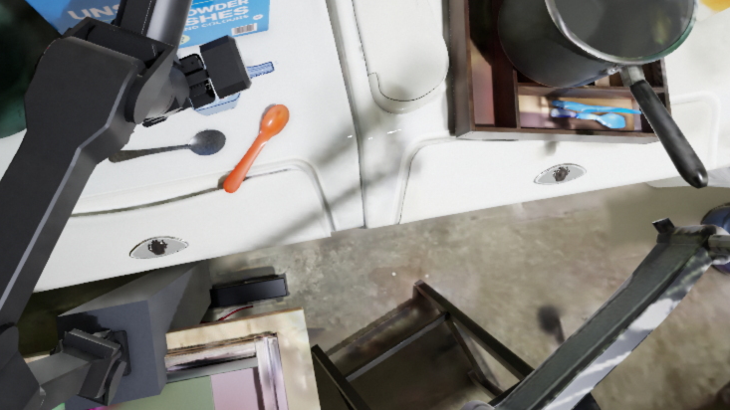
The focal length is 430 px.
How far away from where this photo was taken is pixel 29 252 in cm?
22.8

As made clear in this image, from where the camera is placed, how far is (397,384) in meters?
1.61

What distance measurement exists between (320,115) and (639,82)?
1.324ft

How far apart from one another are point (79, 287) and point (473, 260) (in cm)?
139.5

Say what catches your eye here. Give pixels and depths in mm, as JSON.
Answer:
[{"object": "grey saucepan", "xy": [519, 41], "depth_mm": 637}, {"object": "orange spoon", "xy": [277, 121], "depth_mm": 644}]

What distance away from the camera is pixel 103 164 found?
57.5cm

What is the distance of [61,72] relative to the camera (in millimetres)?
241

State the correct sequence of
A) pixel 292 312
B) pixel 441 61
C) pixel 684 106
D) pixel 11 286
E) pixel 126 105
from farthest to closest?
pixel 684 106 > pixel 292 312 > pixel 441 61 > pixel 126 105 > pixel 11 286

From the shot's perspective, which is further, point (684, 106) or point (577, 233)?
point (577, 233)

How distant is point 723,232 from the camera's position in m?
0.39

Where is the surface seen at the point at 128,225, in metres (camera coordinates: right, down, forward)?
(-0.369, 0.032, 0.608)

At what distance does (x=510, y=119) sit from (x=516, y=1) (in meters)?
0.17

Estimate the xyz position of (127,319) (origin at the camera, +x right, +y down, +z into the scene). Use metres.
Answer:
(-0.367, 0.176, 0.615)

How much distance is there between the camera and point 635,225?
186.7 centimetres

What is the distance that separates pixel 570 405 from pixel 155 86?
1.192 feet

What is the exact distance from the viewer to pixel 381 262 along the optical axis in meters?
1.61

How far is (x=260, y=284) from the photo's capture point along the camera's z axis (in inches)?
55.58

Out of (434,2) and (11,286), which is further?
(434,2)
